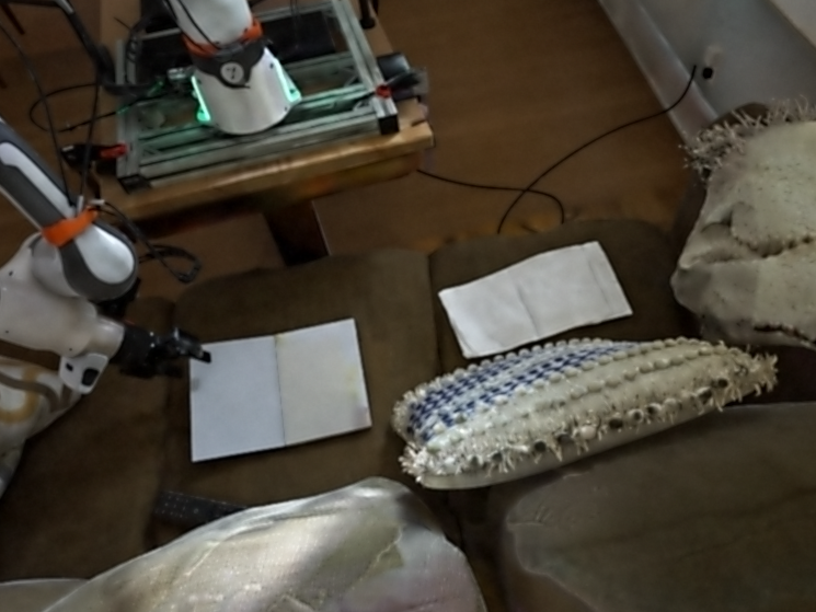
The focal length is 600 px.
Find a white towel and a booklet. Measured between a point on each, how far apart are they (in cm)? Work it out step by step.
White towel: pixel (539, 281), depth ≈ 119.9 cm
Booklet: pixel (300, 379), depth ≈ 111.8 cm
Difference across the image ≈ 49.5 cm
Depth difference = 119.9 - 111.8 = 8.1 cm
Total distance = √(difference across the image² + depth difference²) = √(49.5² + 8.1²) = 50.2 cm
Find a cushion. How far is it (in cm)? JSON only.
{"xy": [651, 547], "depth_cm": 56.1}
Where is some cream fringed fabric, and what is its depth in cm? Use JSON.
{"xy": [802, 234], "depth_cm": 96.5}
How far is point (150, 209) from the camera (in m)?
1.068
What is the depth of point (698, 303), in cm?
111.0
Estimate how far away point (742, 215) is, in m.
1.050
